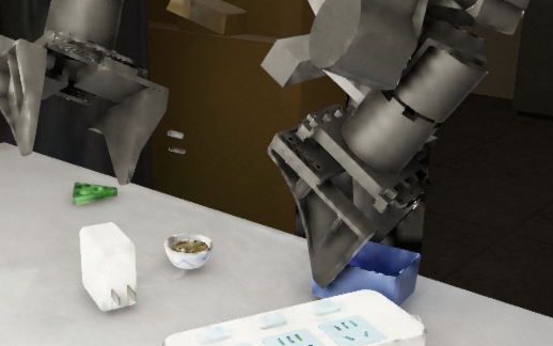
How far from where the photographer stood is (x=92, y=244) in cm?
54.4

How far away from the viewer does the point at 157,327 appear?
53.2 centimetres

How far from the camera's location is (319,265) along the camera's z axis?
1.844ft

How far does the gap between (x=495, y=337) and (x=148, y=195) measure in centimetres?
41.7

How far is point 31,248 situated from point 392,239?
54.7cm

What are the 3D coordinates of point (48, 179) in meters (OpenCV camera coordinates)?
(-0.271, 0.008, 0.843)

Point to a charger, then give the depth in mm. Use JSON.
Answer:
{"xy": [109, 272], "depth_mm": 537}

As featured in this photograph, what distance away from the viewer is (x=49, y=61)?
21.46 inches

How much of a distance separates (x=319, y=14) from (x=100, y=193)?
0.391 m

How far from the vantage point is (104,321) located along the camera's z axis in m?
0.536

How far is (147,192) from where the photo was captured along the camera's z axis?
0.811m

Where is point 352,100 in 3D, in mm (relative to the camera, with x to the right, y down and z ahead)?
(108, -102, 1016)

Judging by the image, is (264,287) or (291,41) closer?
(291,41)

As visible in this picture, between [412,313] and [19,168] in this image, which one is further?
[19,168]

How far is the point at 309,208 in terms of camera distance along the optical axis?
552 mm

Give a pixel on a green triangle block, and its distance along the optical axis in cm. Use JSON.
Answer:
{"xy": [90, 191], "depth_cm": 78.2}

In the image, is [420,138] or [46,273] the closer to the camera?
[420,138]

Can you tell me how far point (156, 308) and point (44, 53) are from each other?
211 millimetres

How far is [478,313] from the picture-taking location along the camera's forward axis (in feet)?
1.862
